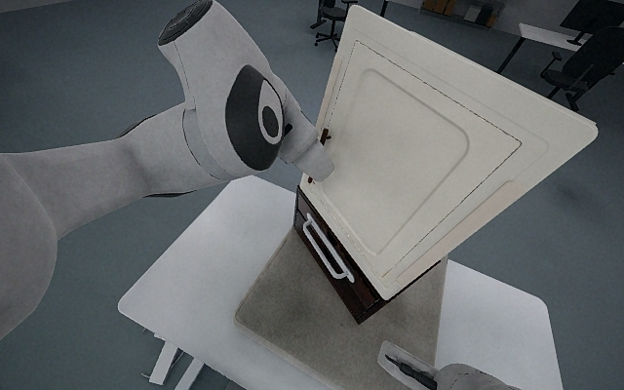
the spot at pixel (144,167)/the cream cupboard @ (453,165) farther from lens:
the cream cupboard @ (453,165)
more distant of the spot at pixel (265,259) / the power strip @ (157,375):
the power strip @ (157,375)
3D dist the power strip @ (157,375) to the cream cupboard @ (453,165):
160.3 cm
